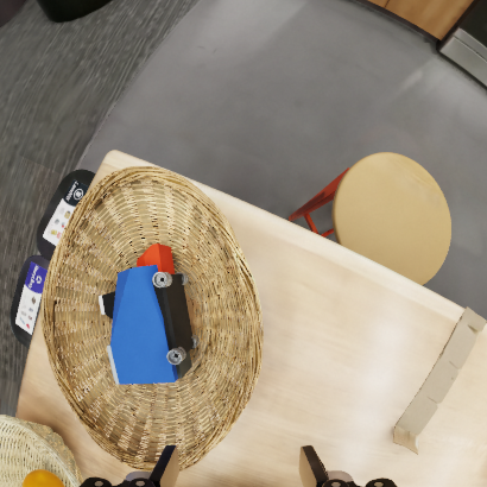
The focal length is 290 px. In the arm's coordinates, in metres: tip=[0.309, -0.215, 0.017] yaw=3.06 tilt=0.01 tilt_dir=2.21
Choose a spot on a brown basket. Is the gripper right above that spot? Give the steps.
Brown basket: pixel (198, 305)
Going straight down, the gripper lands at: (238, 390)
Error right in the picture ≈ -0.035 m
Error up in the picture ≈ 0.082 m
Picture right, in the arm's axes = (cos(yaw), sin(yaw)) = (cos(3.06), sin(3.06)) = (-0.997, 0.082)
Picture up, in the arm's axes = (-sin(yaw), cos(yaw)) = (-0.082, -0.997)
Move = error right * picture right + error up * picture up = -0.035 * (-0.997, 0.082) + 0.082 * (-0.082, -0.997) = (0.028, -0.085) m
New position = tip + move = (0.309, -0.215) + (0.028, -0.085) = (0.337, -0.300) m
Distance to move = sqrt(0.028^2 + (-0.085)^2) = 0.089 m
Lined up (within 0.02 m)? 0.089 >= 0.02, so no
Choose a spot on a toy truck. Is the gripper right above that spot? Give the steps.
Toy truck: pixel (151, 304)
Going straight down, the gripper lands at: (238, 390)
Error right in the picture ≈ -0.063 m
Error up in the picture ≈ 0.087 m
Picture right, in the arm's axes = (cos(yaw), sin(yaw)) = (cos(3.06), sin(3.06)) = (-0.997, 0.082)
Picture up, in the arm's axes = (-sin(yaw), cos(yaw)) = (-0.082, -0.997)
Move = error right * picture right + error up * picture up = -0.063 * (-0.997, 0.082) + 0.087 * (-0.082, -0.997) = (0.056, -0.092) m
New position = tip + move = (0.309, -0.215) + (0.056, -0.092) = (0.365, -0.307) m
Distance to move = sqrt(0.056^2 + (-0.092)^2) = 0.108 m
Lined up (within 0.02 m)? 0.108 >= 0.02, so no
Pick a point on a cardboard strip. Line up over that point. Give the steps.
Cardboard strip: pixel (466, 342)
Going straight down, the gripper lands at: (238, 390)
Error right in the picture ≈ 0.262 m
Error up in the picture ≈ 0.024 m
Picture right, in the arm's axes = (cos(yaw), sin(yaw)) = (cos(3.06), sin(3.06)) = (-0.997, 0.082)
Picture up, in the arm's axes = (-sin(yaw), cos(yaw)) = (-0.082, -0.997)
Move = error right * picture right + error up * picture up = 0.262 * (-0.997, 0.082) + 0.024 * (-0.082, -0.997) = (-0.263, -0.002) m
New position = tip + move = (0.309, -0.215) + (-0.263, -0.002) = (0.046, -0.217) m
Distance to move = sqrt((-0.263)^2 + (-0.002)^2) = 0.263 m
Lined up already (within 0.02 m)? 0.263 >= 0.02, so no
